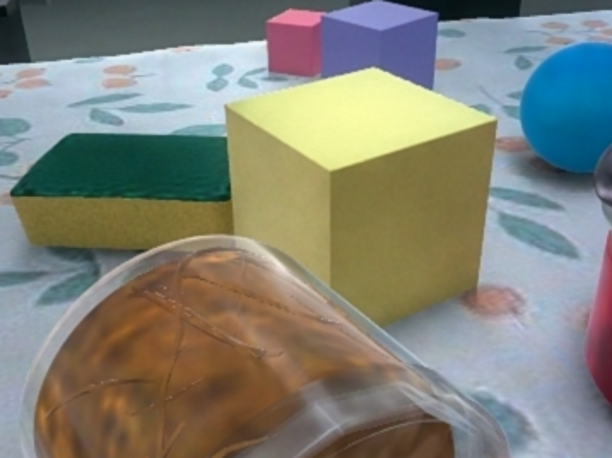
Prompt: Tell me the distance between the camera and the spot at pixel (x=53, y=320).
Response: 11.1 inches

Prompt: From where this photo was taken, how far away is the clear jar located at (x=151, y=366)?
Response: 5.5 inches

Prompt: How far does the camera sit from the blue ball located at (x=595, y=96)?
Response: 13.7 inches

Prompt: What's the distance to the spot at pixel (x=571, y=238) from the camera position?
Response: 13.0 inches

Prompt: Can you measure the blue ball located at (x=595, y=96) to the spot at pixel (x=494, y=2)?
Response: 17.0 inches

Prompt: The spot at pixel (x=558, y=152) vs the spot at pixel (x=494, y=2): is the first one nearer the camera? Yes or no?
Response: yes

